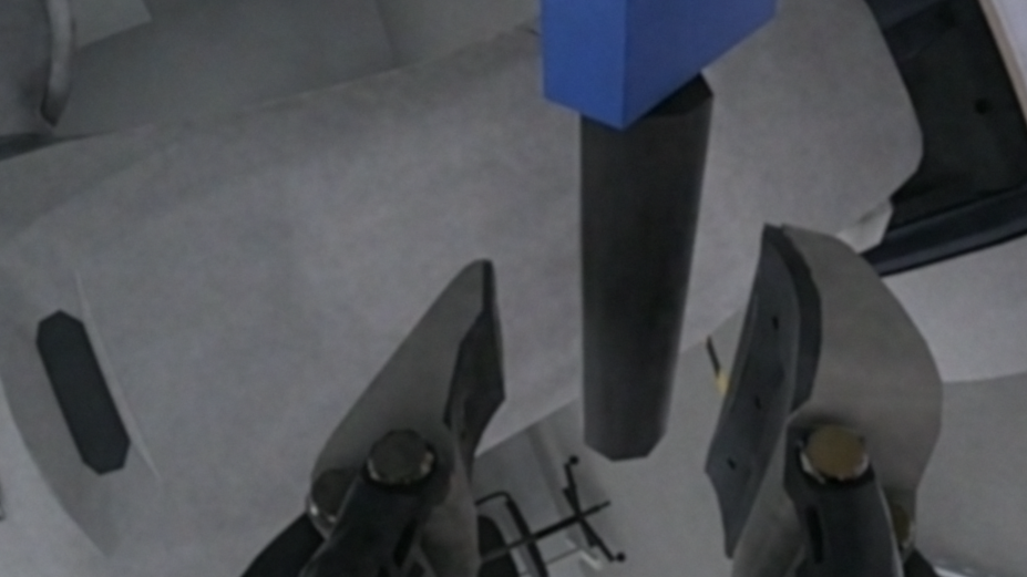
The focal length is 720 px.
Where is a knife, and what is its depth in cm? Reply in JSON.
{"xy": [627, 347], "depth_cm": 13.6}
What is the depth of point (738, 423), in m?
0.117
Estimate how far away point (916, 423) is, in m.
0.080
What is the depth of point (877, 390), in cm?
7.9
